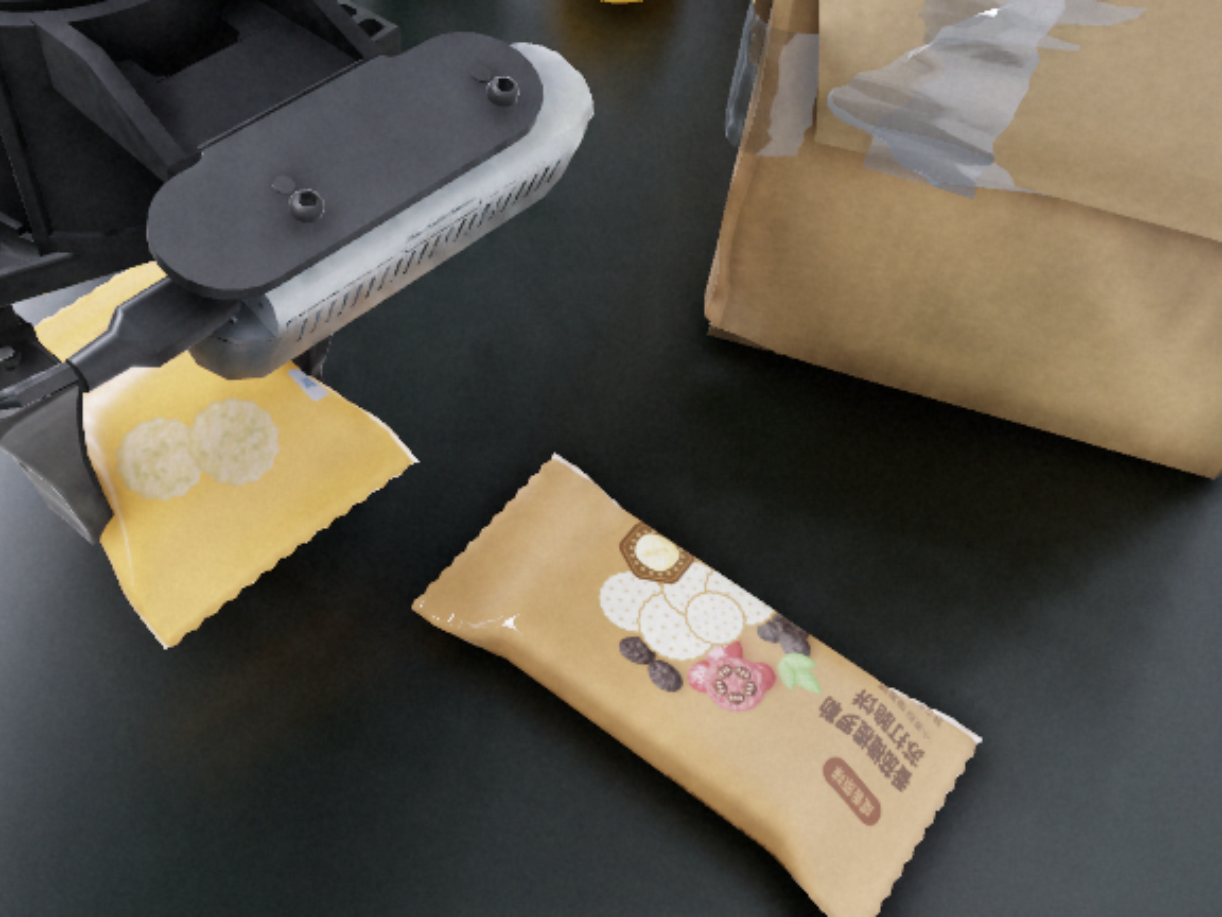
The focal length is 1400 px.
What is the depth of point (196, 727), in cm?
36.2
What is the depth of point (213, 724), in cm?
36.3
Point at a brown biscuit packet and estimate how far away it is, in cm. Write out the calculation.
Location: (805, 773)
Edge pixels: (474, 539), (922, 839)
Size in the image = √((922 − 474)² + (839 − 539)²) = 539 px
Real size ≈ 13.8 cm
Depth = focal length × real size ÷ size in the image = 1400 × 13.8 ÷ 539 = 35.8 cm
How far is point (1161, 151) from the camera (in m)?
0.348
